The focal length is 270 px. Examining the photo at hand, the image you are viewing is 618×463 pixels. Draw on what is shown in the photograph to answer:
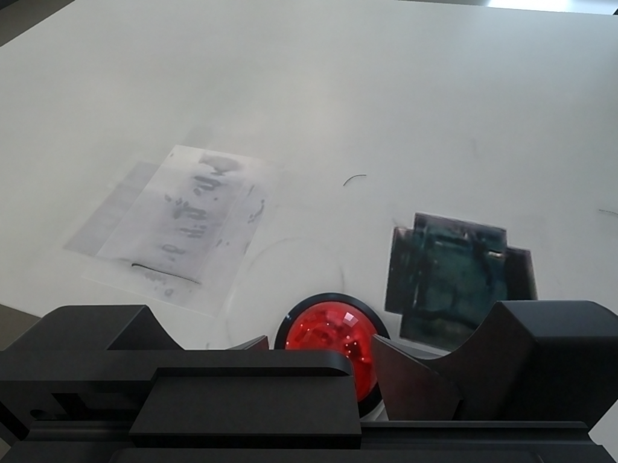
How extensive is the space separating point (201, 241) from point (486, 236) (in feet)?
1.116

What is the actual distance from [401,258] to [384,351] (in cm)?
19.4

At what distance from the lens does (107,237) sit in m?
0.332

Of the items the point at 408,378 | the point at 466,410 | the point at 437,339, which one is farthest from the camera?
the point at 437,339

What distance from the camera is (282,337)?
0.747 feet

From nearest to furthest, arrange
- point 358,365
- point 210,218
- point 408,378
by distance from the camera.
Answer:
point 408,378, point 358,365, point 210,218

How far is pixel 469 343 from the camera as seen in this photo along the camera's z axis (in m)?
0.060

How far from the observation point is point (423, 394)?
3.29 inches

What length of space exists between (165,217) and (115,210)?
0.073 metres

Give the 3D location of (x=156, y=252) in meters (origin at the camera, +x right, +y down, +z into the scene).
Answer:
(-0.183, 0.026, 0.319)

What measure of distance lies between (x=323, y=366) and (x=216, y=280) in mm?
282

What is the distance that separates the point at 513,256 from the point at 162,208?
0.431 m

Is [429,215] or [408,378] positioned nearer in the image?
[408,378]

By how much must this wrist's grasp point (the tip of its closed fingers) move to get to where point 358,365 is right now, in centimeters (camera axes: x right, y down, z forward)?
(3.1, 3.5, 4.2)

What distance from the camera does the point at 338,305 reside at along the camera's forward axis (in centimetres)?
23.0

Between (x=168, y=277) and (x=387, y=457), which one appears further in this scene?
(x=168, y=277)

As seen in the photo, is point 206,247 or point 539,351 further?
point 206,247

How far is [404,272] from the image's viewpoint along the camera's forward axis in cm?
29.5

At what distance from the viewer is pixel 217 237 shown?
0.326m

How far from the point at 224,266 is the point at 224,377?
0.922 feet

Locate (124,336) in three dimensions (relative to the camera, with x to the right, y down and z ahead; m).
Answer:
(-0.033, 0.019, 0.047)

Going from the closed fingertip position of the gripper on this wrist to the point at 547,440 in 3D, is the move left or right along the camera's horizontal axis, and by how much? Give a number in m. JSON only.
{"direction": "right", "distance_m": 0.027}

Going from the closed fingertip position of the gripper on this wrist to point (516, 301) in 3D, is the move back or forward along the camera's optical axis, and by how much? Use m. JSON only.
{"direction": "back", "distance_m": 0.106}

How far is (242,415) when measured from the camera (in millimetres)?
35

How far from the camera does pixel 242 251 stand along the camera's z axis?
1.034 feet

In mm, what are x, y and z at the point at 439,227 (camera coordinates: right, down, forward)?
(157, -5, 322)

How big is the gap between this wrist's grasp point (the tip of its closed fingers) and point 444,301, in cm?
18.2
